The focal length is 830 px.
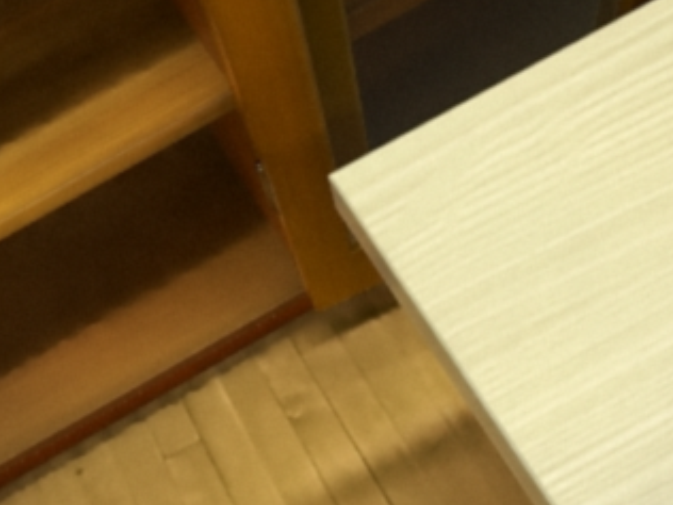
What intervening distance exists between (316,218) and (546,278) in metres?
0.516

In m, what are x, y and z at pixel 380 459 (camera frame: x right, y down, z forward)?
(0.056, 0.265, 1.049)

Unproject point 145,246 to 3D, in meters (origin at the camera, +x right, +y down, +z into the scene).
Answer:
(-0.260, -0.008, 1.119)

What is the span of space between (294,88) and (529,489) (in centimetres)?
45.7

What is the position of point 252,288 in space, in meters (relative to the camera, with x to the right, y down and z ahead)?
(-0.109, 0.047, 1.060)

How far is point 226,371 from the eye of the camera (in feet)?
3.759

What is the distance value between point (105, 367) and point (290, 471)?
10.81 inches

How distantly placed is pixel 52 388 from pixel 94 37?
443 millimetres

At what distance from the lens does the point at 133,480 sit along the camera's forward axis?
1081mm

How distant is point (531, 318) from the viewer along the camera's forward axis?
0.353m

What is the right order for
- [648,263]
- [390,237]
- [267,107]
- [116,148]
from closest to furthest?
[648,263], [390,237], [267,107], [116,148]

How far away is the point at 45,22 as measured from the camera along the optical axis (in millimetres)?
878

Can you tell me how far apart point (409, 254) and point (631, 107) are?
0.125 m

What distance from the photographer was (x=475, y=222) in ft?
1.253

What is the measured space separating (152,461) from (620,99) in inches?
33.87

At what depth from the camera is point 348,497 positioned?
102.8cm

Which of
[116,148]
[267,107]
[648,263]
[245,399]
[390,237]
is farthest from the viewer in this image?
[245,399]

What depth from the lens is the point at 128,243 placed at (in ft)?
3.691

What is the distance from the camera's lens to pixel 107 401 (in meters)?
1.005

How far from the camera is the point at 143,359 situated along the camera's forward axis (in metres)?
1.029

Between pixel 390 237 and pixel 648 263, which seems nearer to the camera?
pixel 648 263

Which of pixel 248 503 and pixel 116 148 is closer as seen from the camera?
pixel 116 148
